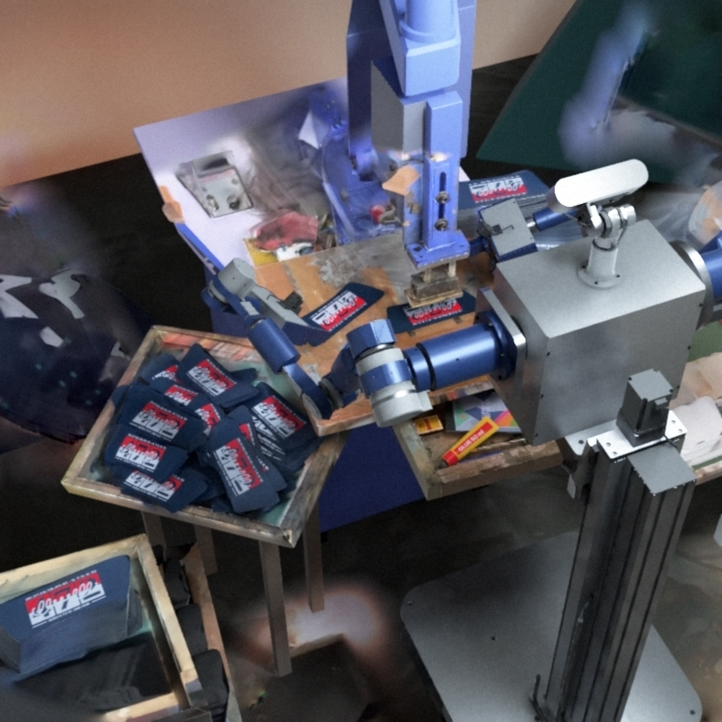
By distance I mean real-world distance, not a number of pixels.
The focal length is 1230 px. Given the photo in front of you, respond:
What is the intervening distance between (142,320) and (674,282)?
234.1cm

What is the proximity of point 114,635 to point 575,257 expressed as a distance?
1128 mm

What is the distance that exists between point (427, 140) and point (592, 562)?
83.7cm

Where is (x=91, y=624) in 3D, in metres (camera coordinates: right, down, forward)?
(-0.506, 0.495, 2.313)

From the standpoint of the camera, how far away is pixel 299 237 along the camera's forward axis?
287.5 centimetres

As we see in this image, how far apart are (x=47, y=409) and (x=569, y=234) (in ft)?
5.739

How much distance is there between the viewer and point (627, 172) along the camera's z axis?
73.43 inches

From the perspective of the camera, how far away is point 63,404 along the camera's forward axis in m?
3.724

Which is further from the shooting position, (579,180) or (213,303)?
(213,303)

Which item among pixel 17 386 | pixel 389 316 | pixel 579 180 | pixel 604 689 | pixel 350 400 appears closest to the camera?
pixel 579 180

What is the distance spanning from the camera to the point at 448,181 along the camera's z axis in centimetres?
239.4

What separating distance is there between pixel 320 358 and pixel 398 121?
53.9 centimetres

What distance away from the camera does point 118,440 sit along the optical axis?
2.671 m

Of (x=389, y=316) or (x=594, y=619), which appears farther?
(x=389, y=316)

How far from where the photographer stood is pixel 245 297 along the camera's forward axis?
2342 mm

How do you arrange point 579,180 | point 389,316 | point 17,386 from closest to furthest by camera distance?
1. point 579,180
2. point 389,316
3. point 17,386

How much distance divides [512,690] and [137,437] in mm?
981

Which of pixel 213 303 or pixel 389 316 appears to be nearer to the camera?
pixel 213 303

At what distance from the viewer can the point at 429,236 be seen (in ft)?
8.151

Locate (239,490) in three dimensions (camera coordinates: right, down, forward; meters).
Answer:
(-0.247, 0.262, 2.500)

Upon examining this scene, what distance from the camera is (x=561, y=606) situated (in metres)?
2.820

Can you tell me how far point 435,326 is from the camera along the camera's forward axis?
2637 mm

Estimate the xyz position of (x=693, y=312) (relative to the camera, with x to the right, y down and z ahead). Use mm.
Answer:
(529, -77, 1961)
